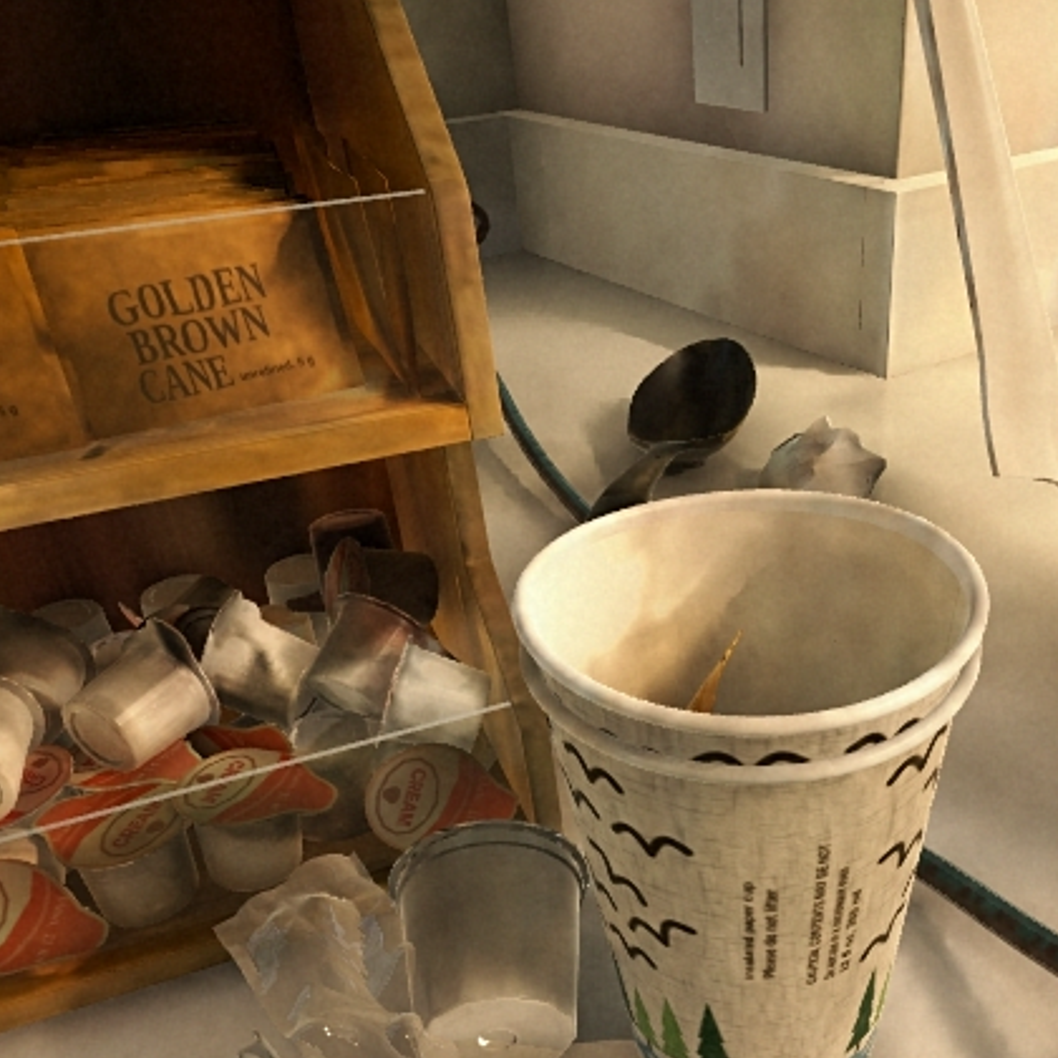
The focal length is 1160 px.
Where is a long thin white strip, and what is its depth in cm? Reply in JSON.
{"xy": [1016, 442], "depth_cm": 7.2}
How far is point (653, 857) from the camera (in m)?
0.21
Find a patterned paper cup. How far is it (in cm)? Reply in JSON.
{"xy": [764, 860], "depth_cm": 20.4}
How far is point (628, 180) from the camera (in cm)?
80.2
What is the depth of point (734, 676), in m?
0.27
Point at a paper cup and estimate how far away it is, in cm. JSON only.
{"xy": [882, 658], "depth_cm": 25.4}
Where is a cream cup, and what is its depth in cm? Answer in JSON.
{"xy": [268, 681], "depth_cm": 33.1}
